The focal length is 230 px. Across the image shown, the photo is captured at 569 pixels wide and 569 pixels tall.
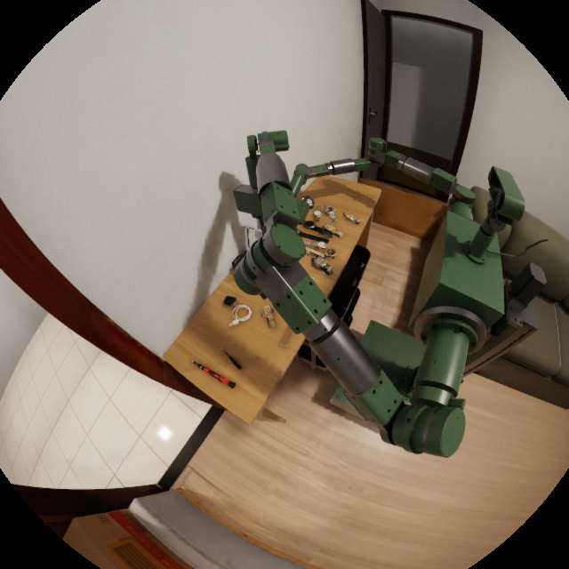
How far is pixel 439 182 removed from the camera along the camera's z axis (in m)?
0.632

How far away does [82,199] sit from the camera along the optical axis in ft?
0.983

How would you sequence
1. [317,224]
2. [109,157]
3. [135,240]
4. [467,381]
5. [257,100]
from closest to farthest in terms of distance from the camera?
[109,157]
[135,240]
[257,100]
[317,224]
[467,381]

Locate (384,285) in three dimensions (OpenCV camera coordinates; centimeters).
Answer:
(77.8, 1.0, 170.3)

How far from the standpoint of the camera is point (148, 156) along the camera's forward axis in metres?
0.388

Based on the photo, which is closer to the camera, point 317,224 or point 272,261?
point 272,261

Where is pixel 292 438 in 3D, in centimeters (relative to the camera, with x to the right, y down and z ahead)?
(4.4, 89.5, 115.0)

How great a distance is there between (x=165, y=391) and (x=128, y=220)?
139.8cm

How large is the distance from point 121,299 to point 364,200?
1.035m

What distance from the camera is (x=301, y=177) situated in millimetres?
772

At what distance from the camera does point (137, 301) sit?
50.8 centimetres

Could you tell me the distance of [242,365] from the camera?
61.5cm

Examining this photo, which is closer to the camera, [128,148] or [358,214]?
[128,148]

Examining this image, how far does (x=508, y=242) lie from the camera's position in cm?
91.8

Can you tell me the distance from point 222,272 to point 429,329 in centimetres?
65.2

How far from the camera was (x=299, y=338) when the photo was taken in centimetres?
64.8

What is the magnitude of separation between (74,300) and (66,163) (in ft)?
0.886

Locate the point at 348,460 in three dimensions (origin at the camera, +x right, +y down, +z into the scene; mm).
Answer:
(362, 1000, 1032)

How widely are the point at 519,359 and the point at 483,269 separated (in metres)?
1.157

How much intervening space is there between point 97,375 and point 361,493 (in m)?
2.163

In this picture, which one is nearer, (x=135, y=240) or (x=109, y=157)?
(x=109, y=157)

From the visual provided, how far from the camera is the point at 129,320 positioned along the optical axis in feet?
1.638

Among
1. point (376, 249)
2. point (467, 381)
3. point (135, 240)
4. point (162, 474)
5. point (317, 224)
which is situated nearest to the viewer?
point (135, 240)
